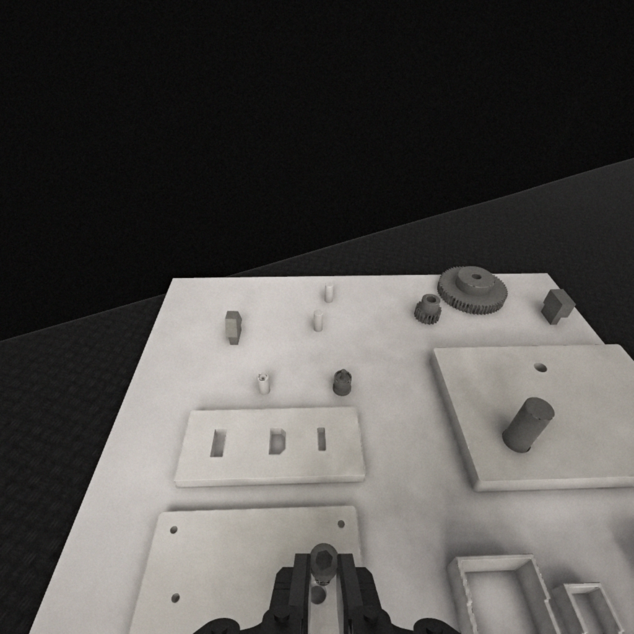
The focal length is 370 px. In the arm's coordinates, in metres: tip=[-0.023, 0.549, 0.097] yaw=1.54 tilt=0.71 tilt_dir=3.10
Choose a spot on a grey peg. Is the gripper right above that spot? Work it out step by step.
Grey peg: at (522, 437)
Spot straight below the gripper: (322, 605)
Offset right in the image: about 0.120 m
Offset up in the image: about 0.077 m
Image right, in the arm's axes = (cos(yaw), sin(yaw)) = (cos(1.54), sin(1.54)) = (0.031, 1.000)
Image up, in the arm's axes = (-sin(yaw), cos(yaw)) = (-1.000, 0.031)
Move = offset right * image right + offset up * image up = 0.120 * (0.031, 1.000) + 0.077 * (-1.000, 0.031) = (-0.073, 0.122) m
Goal = tip + move = (-0.023, 0.549) + (-0.073, 0.122) = (-0.096, 0.671) m
Distance to move = sqrt((-0.073)^2 + 0.122^2) = 0.142 m
Lined up (within 0.02 m)? 0.142 >= 0.02, so no
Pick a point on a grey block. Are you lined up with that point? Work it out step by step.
Grey block: at (235, 322)
Spot straight below the gripper: (322, 605)
Offset right in the image: about -0.067 m
Offset up in the image: about 0.179 m
Image right, in the arm's axes = (cos(yaw), sin(yaw)) = (cos(1.54), sin(1.54)) = (0.031, 1.000)
Image up, in the arm's axes = (-sin(yaw), cos(yaw)) = (-1.000, 0.031)
Move = offset right * image right + offset up * image up = -0.067 * (0.031, 1.000) + 0.179 * (-1.000, 0.031) = (-0.181, -0.061) m
Goal = tip + move = (-0.023, 0.549) + (-0.181, -0.061) = (-0.204, 0.488) m
Distance to move = sqrt((-0.181)^2 + (-0.061)^2) = 0.191 m
Lined up (within 0.02 m)? 0.191 >= 0.02, so no
